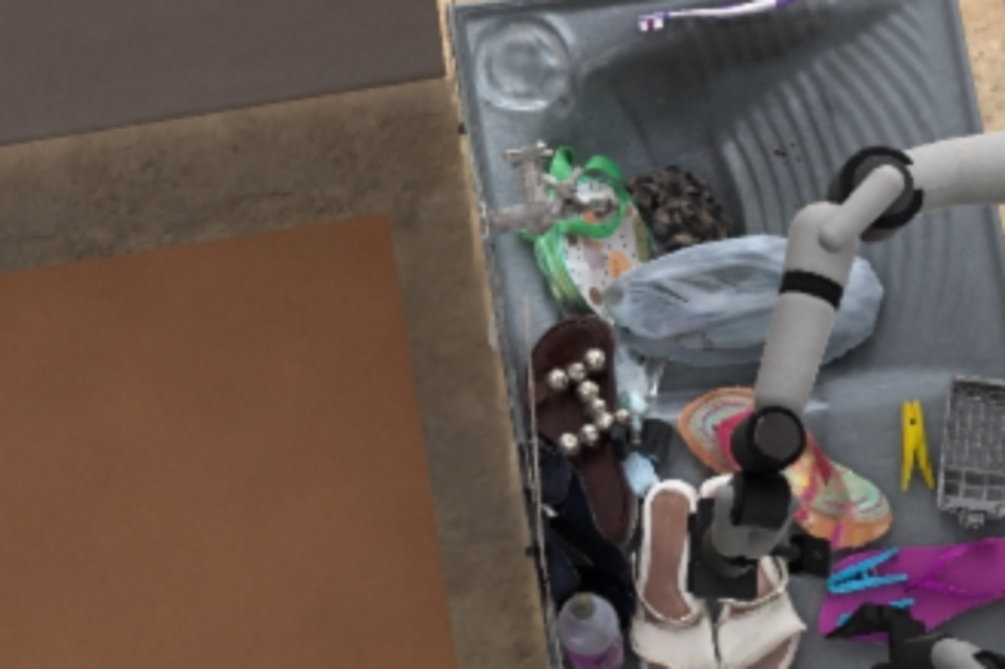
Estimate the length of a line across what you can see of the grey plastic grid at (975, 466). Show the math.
True span ≈ 16.6 cm
Edges: (969, 524), (986, 379)
Span in pixels = √((986 - 969)² + (524 - 379)²) = 146 px
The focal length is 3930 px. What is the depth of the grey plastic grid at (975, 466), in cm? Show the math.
Distance = focal length × true span / span in pixels = 3930 × 16.6 / 146 = 446.8 cm
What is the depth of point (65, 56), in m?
5.163
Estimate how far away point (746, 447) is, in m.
3.869
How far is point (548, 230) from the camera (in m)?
4.213
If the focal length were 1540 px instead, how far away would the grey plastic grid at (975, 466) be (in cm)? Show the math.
Distance = focal length × true span / span in pixels = 1540 × 16.6 / 146 = 175.1 cm
